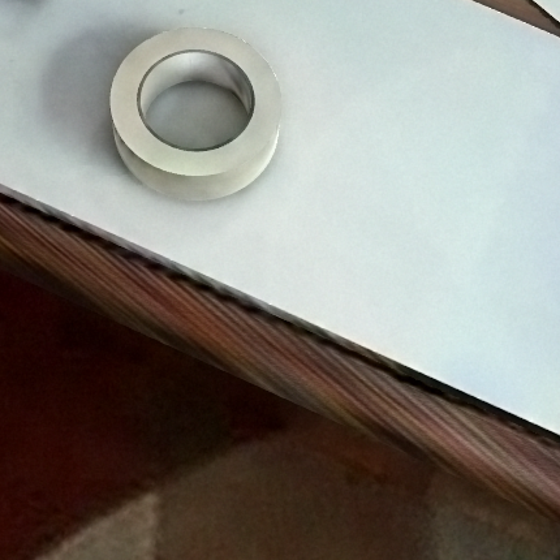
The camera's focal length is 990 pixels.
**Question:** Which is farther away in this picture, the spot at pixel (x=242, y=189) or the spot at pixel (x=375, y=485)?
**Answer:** spot at pixel (x=375, y=485)

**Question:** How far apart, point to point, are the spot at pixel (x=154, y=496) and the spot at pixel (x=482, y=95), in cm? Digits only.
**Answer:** 53.3

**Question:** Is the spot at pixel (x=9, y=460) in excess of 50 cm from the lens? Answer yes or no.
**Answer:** yes

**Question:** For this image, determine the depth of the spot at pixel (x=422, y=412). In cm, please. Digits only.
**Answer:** 71.1

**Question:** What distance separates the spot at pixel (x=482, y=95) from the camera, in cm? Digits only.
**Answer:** 73.1

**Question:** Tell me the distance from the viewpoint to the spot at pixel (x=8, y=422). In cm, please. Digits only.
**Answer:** 102.7

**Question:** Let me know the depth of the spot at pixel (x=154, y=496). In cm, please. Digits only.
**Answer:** 101.0

